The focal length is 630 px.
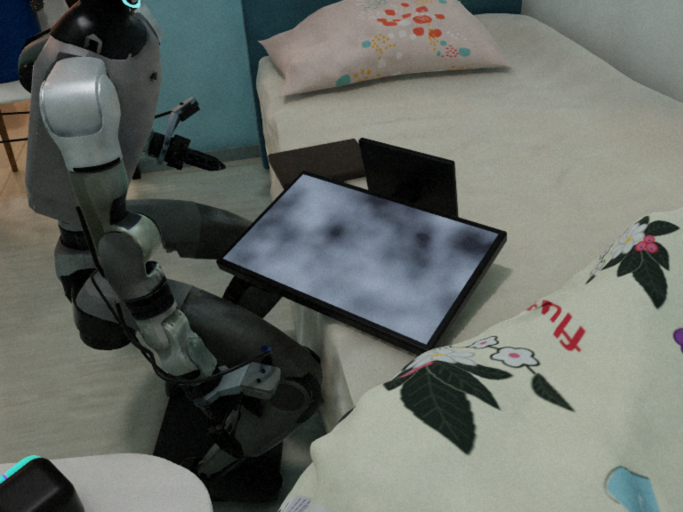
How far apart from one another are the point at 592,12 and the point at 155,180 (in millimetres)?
1523

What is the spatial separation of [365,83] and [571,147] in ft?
2.032

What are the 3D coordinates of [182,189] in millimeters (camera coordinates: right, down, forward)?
(-557, -232, 2226)

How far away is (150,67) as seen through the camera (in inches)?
34.55

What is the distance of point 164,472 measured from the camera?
0.778 metres

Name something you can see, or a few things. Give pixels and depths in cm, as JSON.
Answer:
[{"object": "monitor", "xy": [401, 296], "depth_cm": 92.1}, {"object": "pink patterned pillow", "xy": [424, 34], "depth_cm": 168.4}]

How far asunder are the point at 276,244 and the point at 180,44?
1.356 meters

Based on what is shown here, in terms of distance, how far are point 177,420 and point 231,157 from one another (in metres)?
1.262

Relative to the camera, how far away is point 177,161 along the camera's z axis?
3.923 feet

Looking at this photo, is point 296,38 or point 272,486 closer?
point 272,486

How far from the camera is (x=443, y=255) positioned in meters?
0.960

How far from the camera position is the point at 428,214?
1.026 meters

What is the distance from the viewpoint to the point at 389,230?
40.06 inches

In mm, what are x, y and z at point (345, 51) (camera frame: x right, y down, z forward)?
(10, -534, 1653)

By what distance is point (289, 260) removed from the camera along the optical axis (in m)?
1.012

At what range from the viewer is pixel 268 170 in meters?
2.318

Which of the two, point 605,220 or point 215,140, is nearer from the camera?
point 605,220
